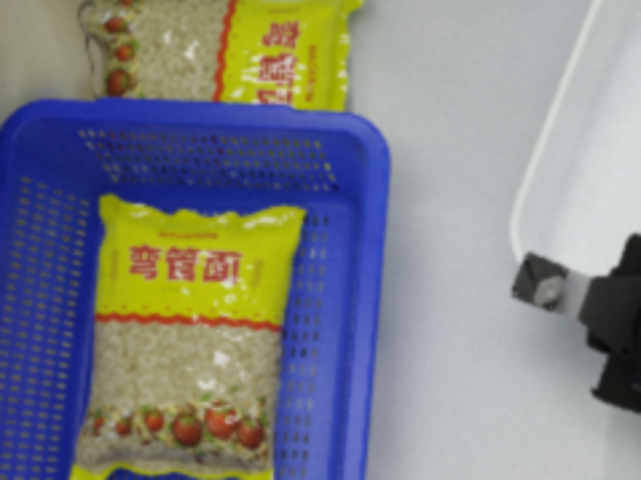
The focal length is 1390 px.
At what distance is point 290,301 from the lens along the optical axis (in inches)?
39.42

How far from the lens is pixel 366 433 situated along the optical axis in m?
0.87

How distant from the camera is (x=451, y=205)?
3.273ft

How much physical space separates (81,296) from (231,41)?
0.21 meters

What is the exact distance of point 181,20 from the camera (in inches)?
40.13

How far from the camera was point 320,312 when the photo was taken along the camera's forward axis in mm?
995

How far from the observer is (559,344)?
960mm

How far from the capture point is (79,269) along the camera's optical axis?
1.03 m

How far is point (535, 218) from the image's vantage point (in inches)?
35.64

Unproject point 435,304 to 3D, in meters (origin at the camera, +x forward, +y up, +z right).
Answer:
(0.985, -0.046, 0.082)

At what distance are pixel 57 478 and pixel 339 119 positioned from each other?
0.33m

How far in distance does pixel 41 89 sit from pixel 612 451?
46.8cm

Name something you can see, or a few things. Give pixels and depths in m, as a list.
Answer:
- yellow pasta bag (199, 387): 0.960 m
- blue plastic basket (366, 175): 0.905 m

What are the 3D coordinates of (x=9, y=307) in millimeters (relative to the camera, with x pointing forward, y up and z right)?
(975, -46, -211)
